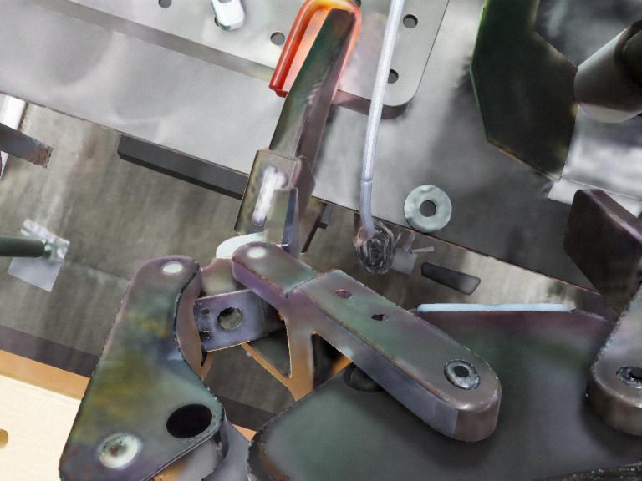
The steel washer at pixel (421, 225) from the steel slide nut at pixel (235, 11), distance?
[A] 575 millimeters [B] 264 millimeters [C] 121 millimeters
C
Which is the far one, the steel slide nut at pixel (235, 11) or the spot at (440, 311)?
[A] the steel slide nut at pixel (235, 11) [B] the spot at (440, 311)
A
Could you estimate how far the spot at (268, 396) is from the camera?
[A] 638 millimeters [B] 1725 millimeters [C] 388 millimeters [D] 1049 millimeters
D
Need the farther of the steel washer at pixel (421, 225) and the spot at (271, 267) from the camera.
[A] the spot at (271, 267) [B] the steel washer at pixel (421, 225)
B
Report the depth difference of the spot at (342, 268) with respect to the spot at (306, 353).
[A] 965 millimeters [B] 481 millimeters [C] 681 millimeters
A
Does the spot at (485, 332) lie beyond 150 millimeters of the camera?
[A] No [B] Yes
A
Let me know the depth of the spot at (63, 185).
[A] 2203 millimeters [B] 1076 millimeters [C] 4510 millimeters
B
